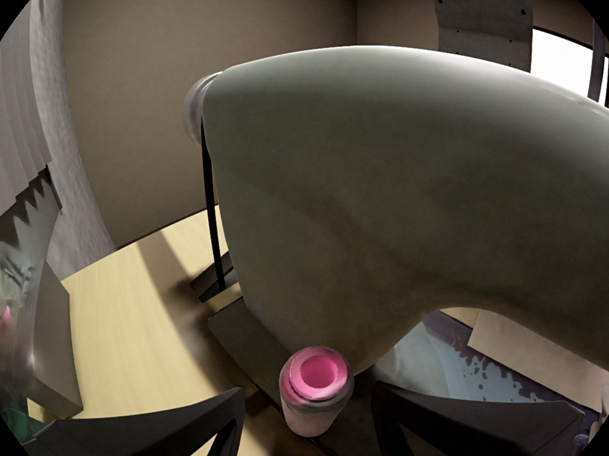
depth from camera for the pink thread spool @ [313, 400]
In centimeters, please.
roughly 7.6 centimeters

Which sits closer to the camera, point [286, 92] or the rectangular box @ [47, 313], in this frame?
point [286, 92]

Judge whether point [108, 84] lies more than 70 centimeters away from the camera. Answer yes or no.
yes

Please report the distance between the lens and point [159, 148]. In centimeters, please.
roughly 159.6 centimeters

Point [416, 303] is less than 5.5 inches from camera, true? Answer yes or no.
yes

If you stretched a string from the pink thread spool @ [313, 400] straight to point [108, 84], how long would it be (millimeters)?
roughly 1979 millimeters

